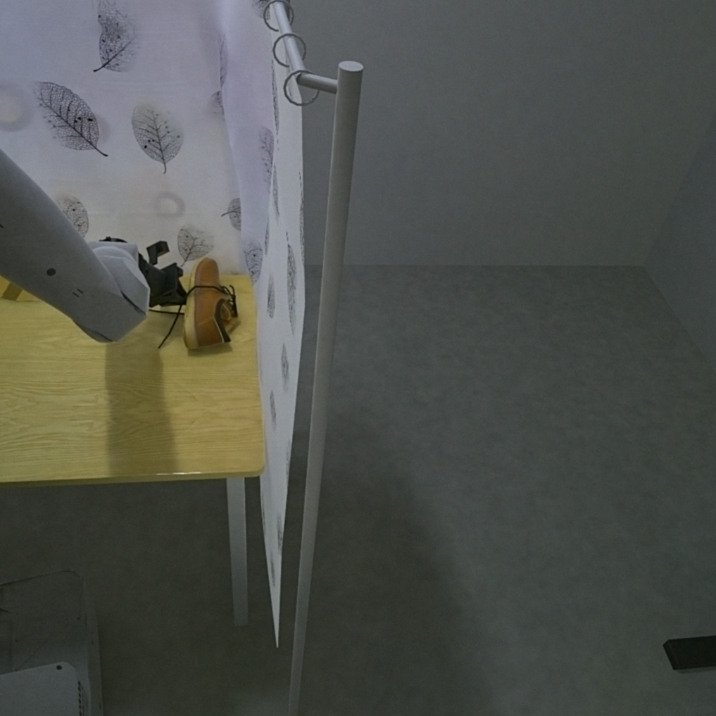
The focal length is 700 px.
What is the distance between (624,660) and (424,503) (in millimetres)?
698

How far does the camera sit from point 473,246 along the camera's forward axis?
306.0cm

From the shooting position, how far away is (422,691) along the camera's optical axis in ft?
5.828

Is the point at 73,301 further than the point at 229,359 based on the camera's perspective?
No

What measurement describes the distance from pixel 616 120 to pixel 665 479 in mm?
1383

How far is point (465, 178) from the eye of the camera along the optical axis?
2812 mm

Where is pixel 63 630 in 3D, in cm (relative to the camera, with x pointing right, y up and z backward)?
(-65.9, -61.0, -155.9)

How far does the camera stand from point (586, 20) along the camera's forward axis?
7.960 feet

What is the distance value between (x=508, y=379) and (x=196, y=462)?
1577 millimetres

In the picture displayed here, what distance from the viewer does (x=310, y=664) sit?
5.897 feet

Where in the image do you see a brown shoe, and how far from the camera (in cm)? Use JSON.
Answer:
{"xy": [207, 321], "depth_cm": 149.6}

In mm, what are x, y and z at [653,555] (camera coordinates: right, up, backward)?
(905, -606, -2132)

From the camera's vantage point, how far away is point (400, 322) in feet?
9.184

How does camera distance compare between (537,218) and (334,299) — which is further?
(537,218)

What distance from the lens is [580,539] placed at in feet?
7.048

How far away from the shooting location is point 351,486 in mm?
2208

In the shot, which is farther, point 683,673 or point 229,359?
point 683,673

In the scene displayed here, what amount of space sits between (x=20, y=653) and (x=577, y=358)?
2.122 m
